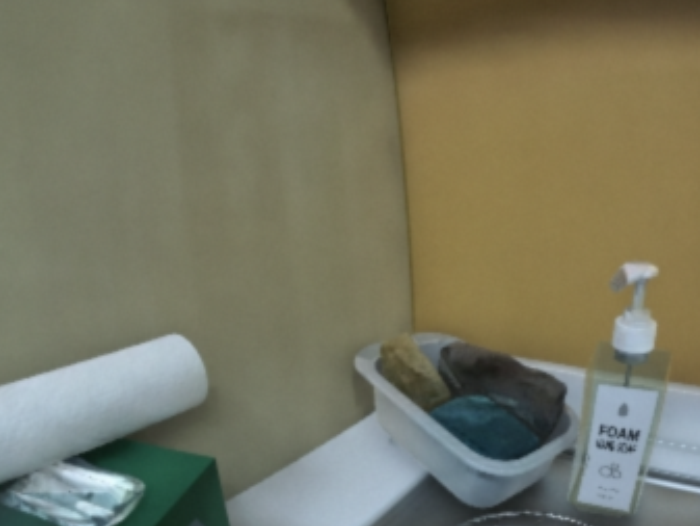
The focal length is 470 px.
Which is at a greater distance from the camera, the dark teal scrubber at (x=487, y=421) or point (x=455, y=194)? Return JSON.
Answer:
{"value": "point (x=455, y=194)"}
Can you tell if point (x=325, y=196) is closer to the camera than the clear soap bottle at (x=636, y=387)? Return JSON.
Answer:
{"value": false}
i need the depth for the white plastic tray at (x=408, y=425)
[centimetres] Return JSON.
Answer:
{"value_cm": 41.1}
Estimate depth: point (x=624, y=215). [centimetres] Return JSON.
Answer:
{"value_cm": 40.2}
How far are point (x=325, y=196) and the white plastic tray at (x=408, y=425) from each other in centimetres? Return JSON.
Answer:
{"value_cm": 23.0}
Is point (x=516, y=198) or is point (x=688, y=273) the farther one from the camera? Return JSON.
Answer:
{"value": "point (x=516, y=198)"}
Pick the farther one: point (x=428, y=364) or point (x=622, y=402). Return JSON.
Answer:
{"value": "point (x=428, y=364)"}
